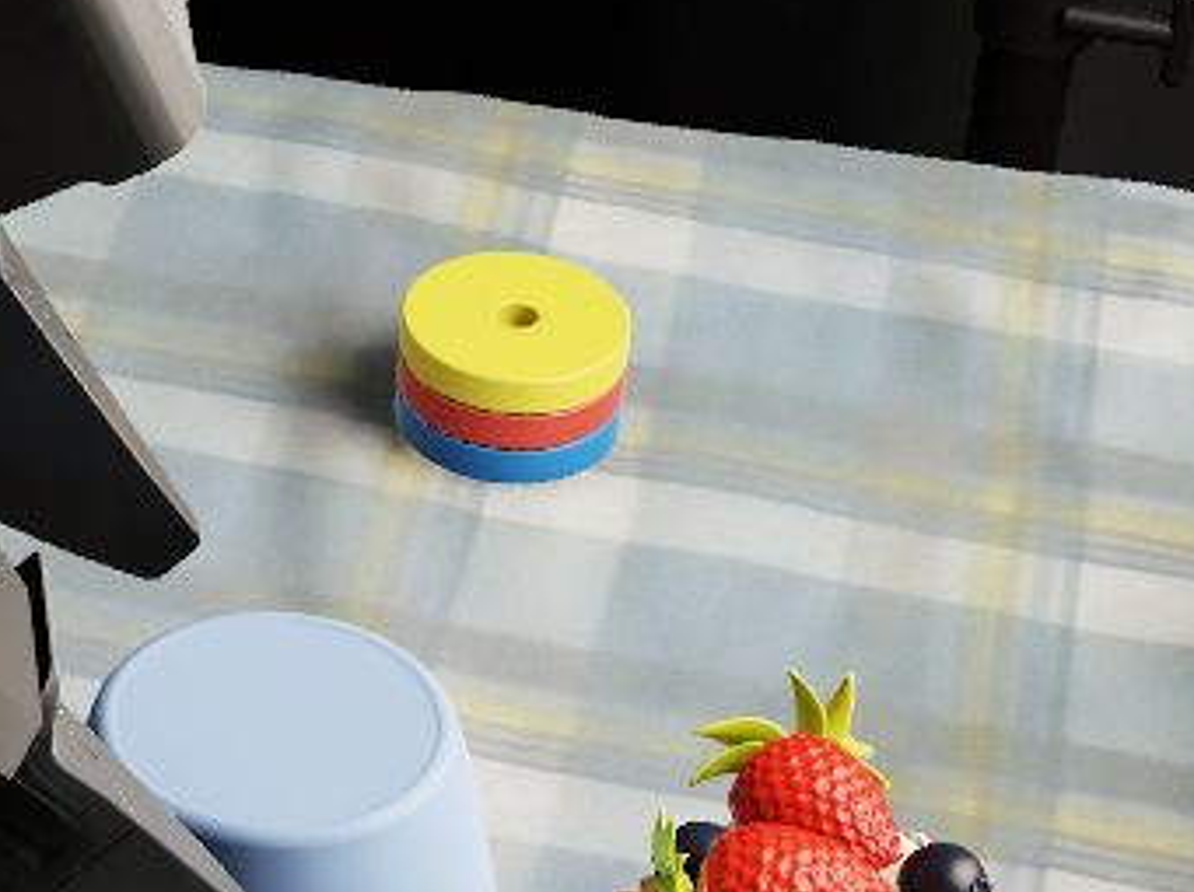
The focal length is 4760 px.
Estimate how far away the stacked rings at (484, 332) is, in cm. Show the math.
Actual span ≈ 4.3 cm
Opposite edges: (400, 332), (630, 332)
Span in pixels = 630 - 400 = 230 px
Distance = focal length * actual span / span in pixels = 4760 * 4.3 / 230 = 89.0 cm
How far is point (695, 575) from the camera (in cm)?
87.1
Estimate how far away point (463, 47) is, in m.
1.457
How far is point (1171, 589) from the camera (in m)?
0.879
